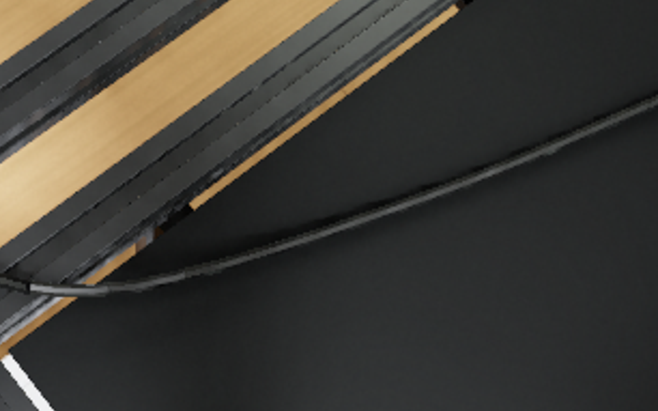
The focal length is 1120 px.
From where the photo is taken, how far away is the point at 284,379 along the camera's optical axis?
1.720 feet

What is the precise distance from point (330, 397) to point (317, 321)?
36 millimetres

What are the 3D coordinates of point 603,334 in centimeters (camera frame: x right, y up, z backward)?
(13.2, -6.3, -55.6)

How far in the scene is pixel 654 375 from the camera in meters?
0.554

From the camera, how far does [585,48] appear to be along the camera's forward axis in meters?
0.599

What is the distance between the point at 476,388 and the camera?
538 mm

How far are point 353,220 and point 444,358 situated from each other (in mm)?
78

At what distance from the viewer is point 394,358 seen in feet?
1.758

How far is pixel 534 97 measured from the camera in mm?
587

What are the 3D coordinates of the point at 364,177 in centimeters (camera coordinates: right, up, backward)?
(1.7, 1.4, -56.0)

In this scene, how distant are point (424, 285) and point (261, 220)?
85 millimetres

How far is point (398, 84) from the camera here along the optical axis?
577mm

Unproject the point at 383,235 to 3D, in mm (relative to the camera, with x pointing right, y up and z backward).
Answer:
(26, -15, -553)

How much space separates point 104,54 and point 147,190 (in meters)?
0.069

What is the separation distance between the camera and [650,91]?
59.8 cm

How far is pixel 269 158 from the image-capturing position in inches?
21.85
